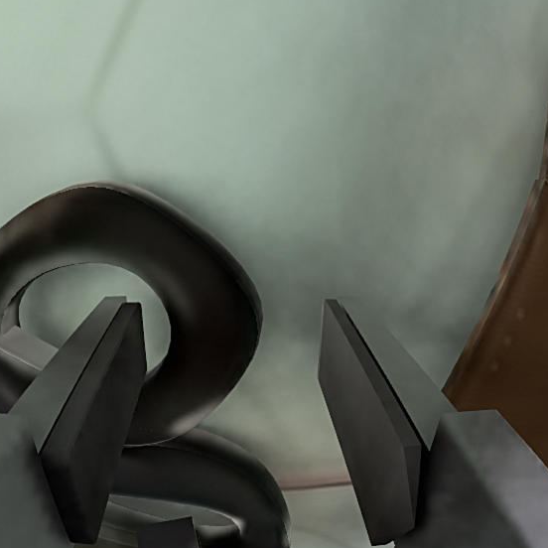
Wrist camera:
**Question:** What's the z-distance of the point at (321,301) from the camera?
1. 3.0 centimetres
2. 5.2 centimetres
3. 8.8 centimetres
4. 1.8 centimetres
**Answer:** 3

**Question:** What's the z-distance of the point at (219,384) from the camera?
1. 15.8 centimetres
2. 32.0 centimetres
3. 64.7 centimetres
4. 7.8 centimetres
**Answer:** 4

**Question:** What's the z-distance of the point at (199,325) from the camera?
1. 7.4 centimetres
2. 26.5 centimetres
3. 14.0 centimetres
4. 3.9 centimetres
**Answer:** 1

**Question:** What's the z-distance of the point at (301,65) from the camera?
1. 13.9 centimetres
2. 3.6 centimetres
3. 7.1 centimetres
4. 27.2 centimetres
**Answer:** 3

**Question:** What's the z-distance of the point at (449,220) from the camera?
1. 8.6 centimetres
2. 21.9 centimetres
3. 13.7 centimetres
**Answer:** 1

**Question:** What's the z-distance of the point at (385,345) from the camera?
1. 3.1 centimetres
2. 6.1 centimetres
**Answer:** 2

